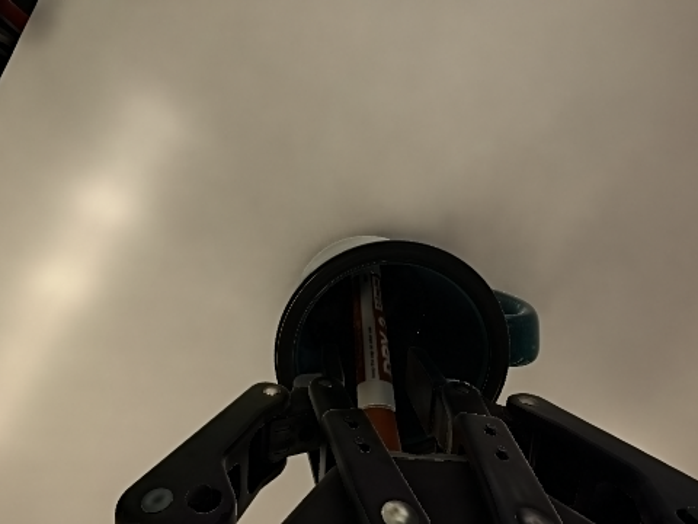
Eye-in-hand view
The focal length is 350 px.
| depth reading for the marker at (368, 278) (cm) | 20.1 |
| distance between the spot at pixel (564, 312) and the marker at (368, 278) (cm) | 15.4 |
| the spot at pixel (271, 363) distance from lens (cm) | 24.5 |
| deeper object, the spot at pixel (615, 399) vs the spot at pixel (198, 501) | spot at pixel (615, 399) |
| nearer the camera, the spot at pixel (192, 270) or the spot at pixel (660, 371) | spot at pixel (192, 270) |
